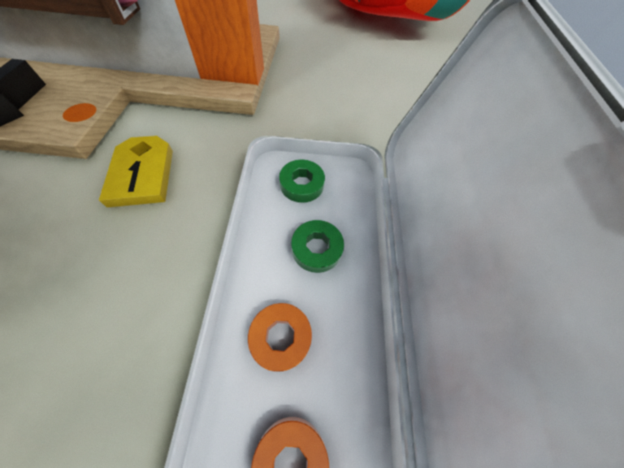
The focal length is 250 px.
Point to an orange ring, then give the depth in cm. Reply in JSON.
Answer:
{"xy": [301, 435], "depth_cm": 10.0}

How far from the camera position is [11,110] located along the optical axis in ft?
0.566

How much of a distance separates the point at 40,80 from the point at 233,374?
0.871 feet

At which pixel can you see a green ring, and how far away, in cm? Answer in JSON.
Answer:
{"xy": [310, 229], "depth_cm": 14.4}

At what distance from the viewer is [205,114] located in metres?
0.212

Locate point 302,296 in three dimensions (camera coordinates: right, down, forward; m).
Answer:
(-0.005, 0.034, 0.135)

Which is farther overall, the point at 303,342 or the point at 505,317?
the point at 303,342

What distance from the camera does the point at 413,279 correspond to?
0.121 metres

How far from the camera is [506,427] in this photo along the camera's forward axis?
73 millimetres

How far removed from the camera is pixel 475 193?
10.0 centimetres

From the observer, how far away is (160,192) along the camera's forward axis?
0.524 ft

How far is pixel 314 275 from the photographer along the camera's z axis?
5.54 inches

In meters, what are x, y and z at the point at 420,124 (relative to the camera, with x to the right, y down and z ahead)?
(0.063, -0.064, 0.145)

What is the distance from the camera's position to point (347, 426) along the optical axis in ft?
0.358

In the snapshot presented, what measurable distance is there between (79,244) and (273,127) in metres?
0.156

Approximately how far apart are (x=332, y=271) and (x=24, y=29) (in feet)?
0.981

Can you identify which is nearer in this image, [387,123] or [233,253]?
[233,253]

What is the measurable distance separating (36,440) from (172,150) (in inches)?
6.76

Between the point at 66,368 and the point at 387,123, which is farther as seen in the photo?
the point at 387,123

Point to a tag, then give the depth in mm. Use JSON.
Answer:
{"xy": [140, 173], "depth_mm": 166}
